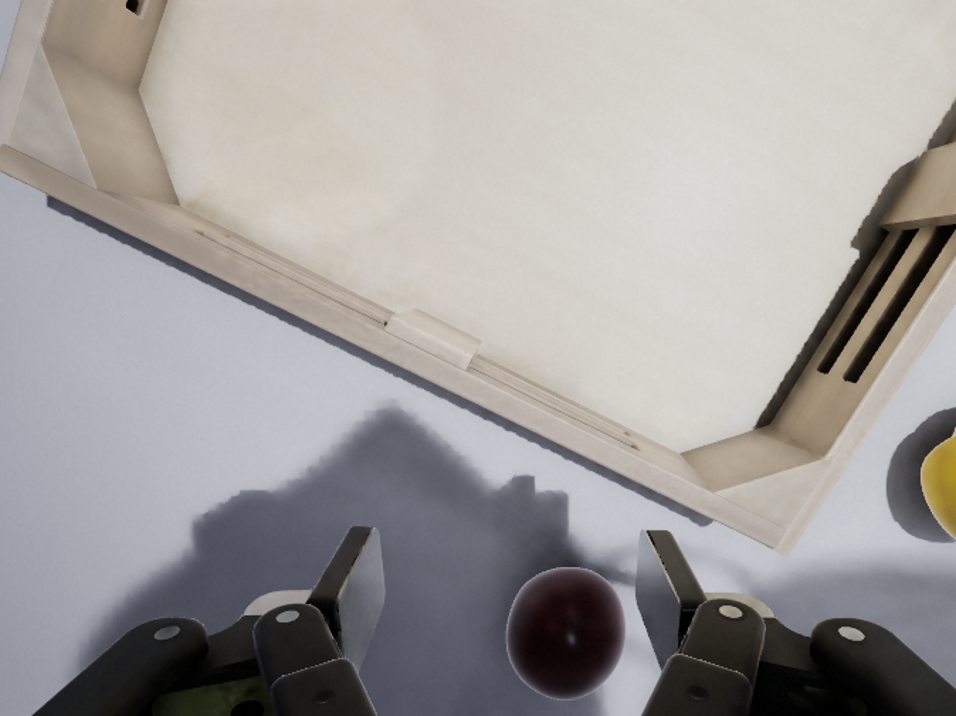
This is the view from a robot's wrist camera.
Q1. open gripper how much for the dark red plum (inches)?
A1. 1.9 inches

Q2. Camera distance of the dark red plum (inches)?
A2. 9.1 inches

